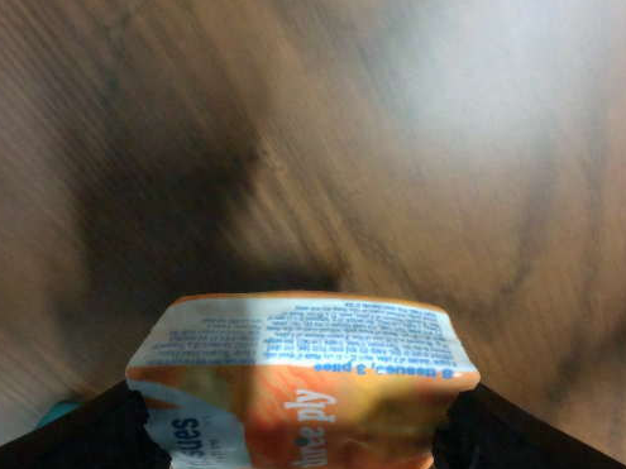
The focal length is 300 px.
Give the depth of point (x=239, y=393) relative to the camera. 2.6 in.
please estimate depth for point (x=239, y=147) 4.1 in.
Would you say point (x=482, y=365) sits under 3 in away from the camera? No.
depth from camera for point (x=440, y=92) 3.7 in.
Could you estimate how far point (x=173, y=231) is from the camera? 4.8 in.
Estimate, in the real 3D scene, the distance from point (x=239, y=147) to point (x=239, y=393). 3.0 in.
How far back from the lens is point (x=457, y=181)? 4.2 in.
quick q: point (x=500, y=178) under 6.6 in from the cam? Yes.
